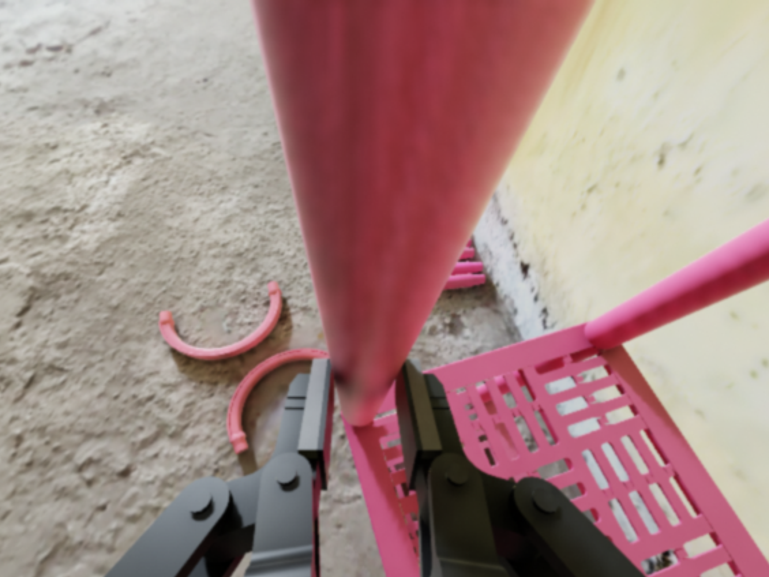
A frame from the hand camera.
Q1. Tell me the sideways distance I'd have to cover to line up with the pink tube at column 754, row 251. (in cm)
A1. Roughly 17.9 centimeters right for the pink tube at column 754, row 251.

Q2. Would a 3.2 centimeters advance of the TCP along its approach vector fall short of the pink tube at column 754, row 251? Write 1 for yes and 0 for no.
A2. 1

